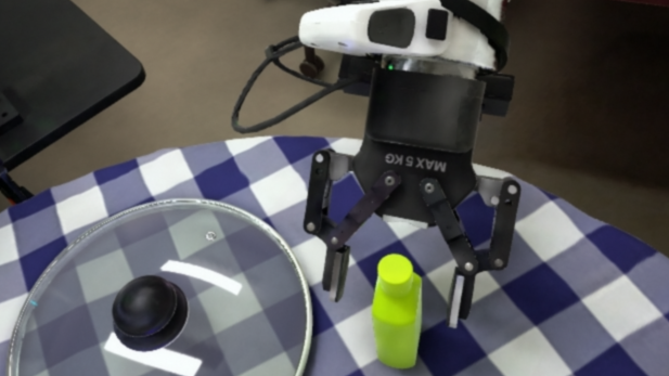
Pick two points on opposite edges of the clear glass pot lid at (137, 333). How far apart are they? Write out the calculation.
True size ≈ 24.7 cm
Endpoints: (12, 333), (312, 333)
Apparent size = 312 - 12 = 300 px
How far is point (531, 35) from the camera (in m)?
1.735
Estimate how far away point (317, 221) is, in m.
0.438
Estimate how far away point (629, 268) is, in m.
0.503
